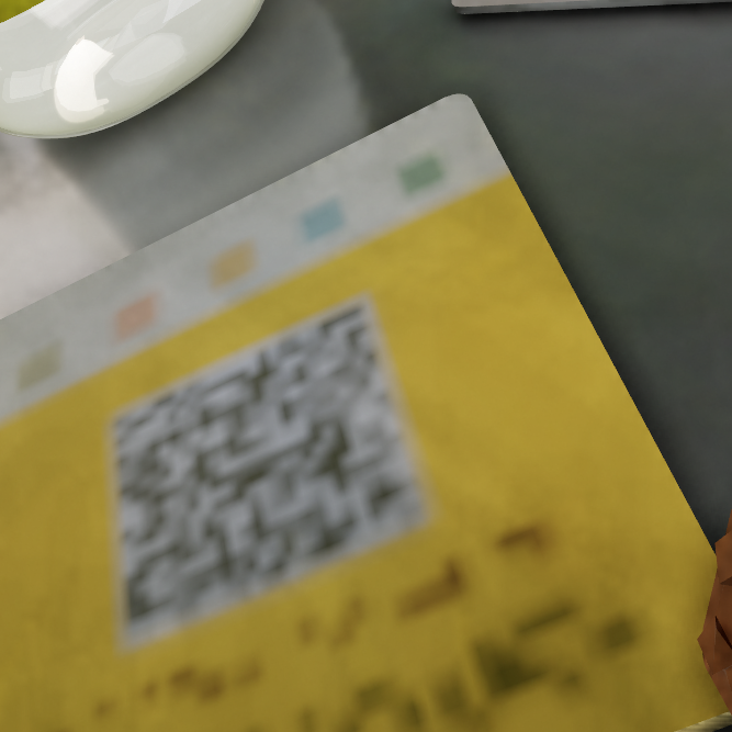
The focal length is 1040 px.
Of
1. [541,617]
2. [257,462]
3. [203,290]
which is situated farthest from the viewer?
[203,290]

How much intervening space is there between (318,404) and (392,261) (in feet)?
0.07

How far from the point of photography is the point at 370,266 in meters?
0.12

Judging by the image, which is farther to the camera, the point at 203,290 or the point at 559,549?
the point at 203,290

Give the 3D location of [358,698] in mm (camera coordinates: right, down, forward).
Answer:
(-1, 29, 94)

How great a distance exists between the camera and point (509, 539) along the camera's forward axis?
97mm

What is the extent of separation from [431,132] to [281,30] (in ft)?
0.16

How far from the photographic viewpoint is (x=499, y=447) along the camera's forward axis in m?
0.10

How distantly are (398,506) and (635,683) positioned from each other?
1.10 inches

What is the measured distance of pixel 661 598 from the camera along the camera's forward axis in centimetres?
8.9

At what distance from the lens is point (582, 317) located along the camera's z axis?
0.11 metres

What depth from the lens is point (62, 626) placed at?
11.1cm

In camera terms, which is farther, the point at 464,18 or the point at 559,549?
the point at 464,18

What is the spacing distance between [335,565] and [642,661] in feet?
0.10

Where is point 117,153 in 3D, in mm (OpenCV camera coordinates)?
(-41, -35, 168)

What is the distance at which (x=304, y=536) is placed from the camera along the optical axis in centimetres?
10.6

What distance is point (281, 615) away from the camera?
0.334 feet

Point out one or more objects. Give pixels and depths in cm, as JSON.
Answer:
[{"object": "yellow qr code card", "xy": [431, 537], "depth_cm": 10.0}]
